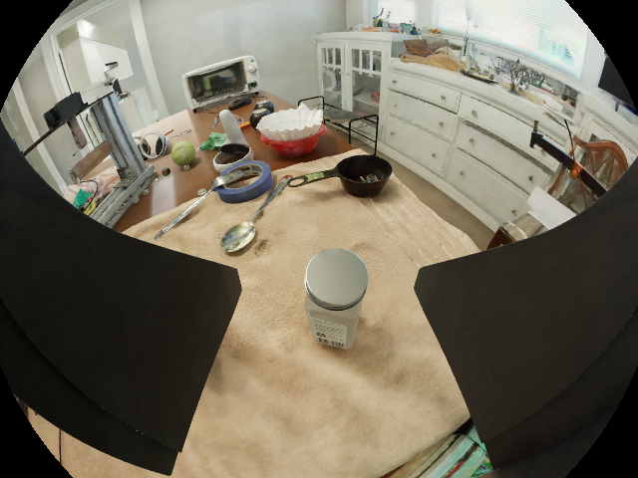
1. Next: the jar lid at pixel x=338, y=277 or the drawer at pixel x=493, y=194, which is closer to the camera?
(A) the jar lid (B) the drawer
A
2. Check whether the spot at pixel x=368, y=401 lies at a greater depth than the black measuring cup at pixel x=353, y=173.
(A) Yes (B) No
B
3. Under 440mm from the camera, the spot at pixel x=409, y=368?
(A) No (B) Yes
B
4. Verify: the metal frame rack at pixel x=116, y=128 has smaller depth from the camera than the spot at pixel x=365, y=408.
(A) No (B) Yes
A
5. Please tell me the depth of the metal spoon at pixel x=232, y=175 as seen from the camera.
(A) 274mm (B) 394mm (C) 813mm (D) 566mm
B
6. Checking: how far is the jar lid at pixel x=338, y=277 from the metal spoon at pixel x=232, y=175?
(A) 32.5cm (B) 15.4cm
A
